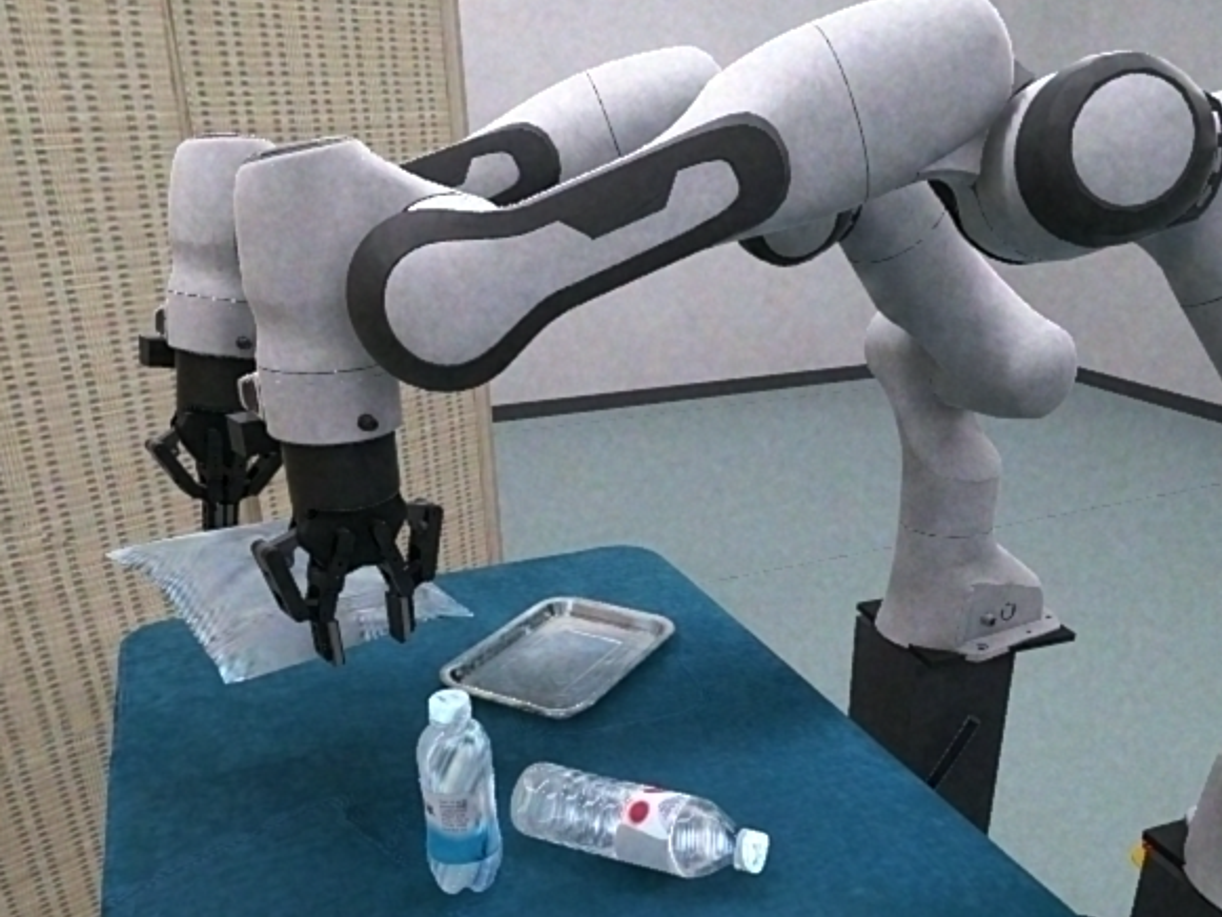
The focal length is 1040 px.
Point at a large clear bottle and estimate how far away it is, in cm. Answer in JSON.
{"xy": [539, 802], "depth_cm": 87.7}
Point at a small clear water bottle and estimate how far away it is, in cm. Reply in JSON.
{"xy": [465, 854], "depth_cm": 82.6}
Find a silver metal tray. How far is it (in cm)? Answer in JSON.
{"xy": [592, 653], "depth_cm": 122.8}
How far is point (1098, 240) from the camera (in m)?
0.603
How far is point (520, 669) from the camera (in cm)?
119.1
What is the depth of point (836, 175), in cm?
62.3
